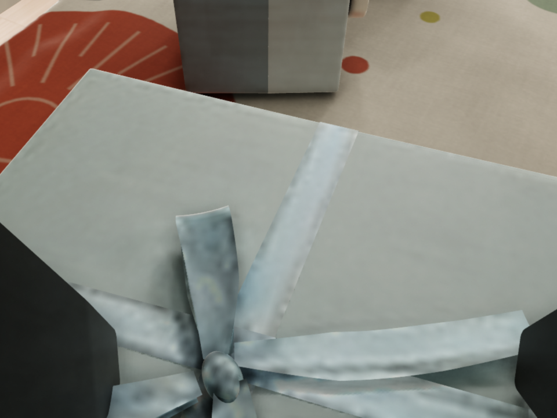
Estimate depth: the point at (413, 57). Tell me briefly. -> Maybe 29.2 centimetres.
Estimate depth: the point at (72, 126). Tell me briefly. -> Maybe 15.0 centimetres.
Estimate depth: the point at (535, 83). Tell me briefly. -> Maybe 28.0 centimetres.
Estimate depth: the point at (303, 375). Tell me briefly. -> Maybe 10.5 centimetres.
Estimate depth: the point at (109, 391). Tell me briefly. -> Maybe 9.7 centimetres.
Estimate depth: the point at (83, 280). Tell me briefly. -> Maybe 12.0 centimetres.
Give the 3D distance separating the point at (303, 375) and the point at (109, 391). Tell me briefly. -> About 3.5 centimetres apart.
